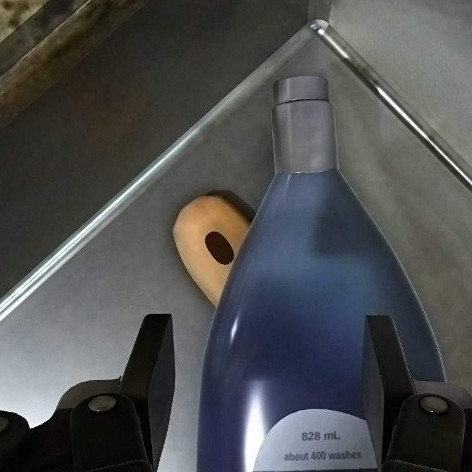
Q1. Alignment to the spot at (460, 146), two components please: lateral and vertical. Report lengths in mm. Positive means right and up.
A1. 92, 16

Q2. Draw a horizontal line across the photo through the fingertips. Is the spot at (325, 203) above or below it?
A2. above

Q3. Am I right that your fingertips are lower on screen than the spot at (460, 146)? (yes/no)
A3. yes

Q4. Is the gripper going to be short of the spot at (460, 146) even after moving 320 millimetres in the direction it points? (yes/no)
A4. no

